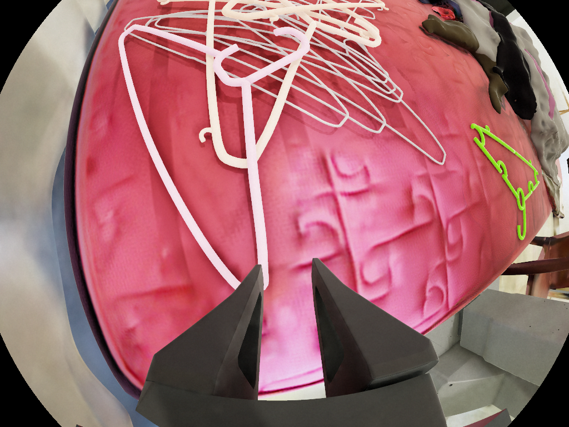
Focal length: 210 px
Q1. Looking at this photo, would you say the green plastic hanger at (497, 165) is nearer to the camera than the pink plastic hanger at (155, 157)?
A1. no

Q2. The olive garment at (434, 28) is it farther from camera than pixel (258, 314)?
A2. yes

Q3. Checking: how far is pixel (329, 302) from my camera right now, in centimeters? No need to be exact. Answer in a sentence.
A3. From the lens, pixel (329, 302) is about 7 centimeters away.

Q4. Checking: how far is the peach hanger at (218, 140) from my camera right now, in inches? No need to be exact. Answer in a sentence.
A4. The peach hanger at (218, 140) lies at roughly 7 inches from the camera.

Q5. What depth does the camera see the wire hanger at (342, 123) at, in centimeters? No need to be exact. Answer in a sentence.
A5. The distance between the lens and the wire hanger at (342, 123) is 20 centimeters.

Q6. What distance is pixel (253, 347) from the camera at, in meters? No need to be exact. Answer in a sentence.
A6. From the lens, pixel (253, 347) is about 0.08 meters away.

